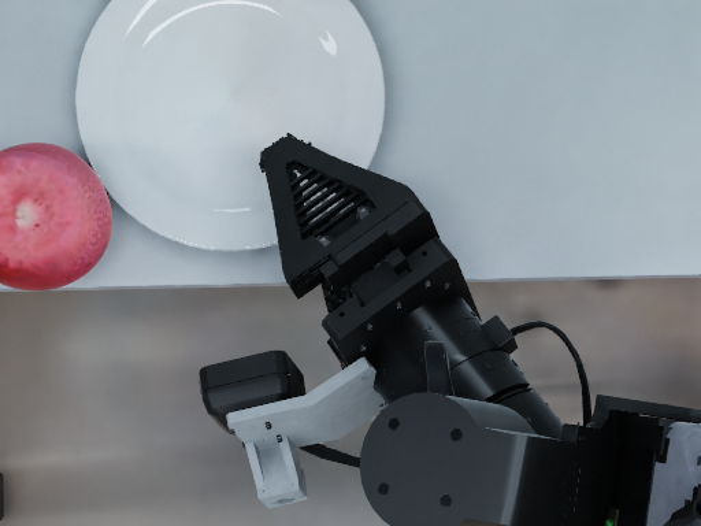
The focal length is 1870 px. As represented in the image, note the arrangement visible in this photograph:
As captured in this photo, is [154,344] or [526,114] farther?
[154,344]

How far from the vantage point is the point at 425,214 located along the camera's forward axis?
2.652ft

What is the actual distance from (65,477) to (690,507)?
1.05 meters

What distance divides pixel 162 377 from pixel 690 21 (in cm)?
82.4

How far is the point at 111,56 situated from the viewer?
94.7cm

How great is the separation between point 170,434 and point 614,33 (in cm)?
81.6

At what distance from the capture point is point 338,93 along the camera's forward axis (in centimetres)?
95.1

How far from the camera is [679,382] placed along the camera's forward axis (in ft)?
5.55

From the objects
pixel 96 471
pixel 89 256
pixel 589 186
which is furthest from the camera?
pixel 96 471

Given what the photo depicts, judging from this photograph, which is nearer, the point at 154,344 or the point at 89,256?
the point at 89,256

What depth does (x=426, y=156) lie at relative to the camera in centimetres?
95.5

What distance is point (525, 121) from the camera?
3.141 ft

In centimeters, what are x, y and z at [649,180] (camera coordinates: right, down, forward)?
(15.3, -4.2, 95.6)

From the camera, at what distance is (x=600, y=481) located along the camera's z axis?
790 millimetres

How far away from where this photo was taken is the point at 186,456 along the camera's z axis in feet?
5.48

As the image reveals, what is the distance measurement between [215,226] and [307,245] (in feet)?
0.45

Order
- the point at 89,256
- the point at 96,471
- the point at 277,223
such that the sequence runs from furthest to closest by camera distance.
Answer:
the point at 96,471
the point at 89,256
the point at 277,223

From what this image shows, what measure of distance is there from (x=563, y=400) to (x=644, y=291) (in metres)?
0.12

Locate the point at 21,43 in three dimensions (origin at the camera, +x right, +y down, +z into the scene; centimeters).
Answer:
(-16.8, -11.2, 95.5)

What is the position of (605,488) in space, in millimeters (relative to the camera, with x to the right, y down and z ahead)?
(109, 96, 796)

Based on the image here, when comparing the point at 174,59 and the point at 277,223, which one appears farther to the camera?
the point at 174,59

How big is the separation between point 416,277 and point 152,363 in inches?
35.04

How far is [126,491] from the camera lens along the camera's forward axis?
5.470 feet
